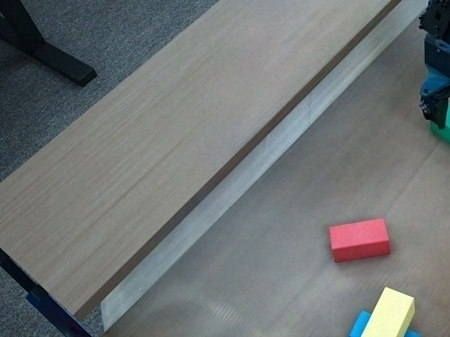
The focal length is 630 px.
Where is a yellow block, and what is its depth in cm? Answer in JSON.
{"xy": [393, 304], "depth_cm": 57.9}
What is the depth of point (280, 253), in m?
0.707
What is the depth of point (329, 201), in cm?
74.0
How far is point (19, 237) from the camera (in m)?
0.619
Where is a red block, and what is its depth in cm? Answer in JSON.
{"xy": [365, 244], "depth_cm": 66.0}
